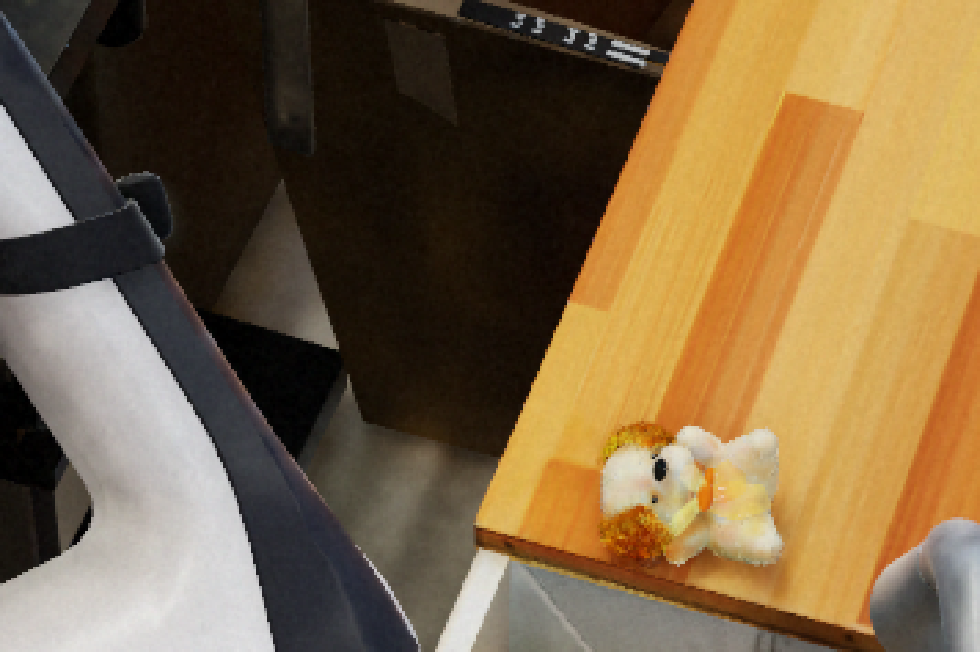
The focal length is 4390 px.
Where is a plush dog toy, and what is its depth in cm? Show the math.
Location: (719, 504)
Opposite edges: (600, 491), (773, 495)
Apparent span = √((773 - 600)² + (495 - 491)²) = 173 px
Real span ≈ 5.9 cm
Depth = focal length × real span / apparent span = 4390 × 5.9 / 173 = 149.7 cm
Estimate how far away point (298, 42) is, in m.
1.66
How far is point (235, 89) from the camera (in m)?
2.21
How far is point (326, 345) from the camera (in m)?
2.28
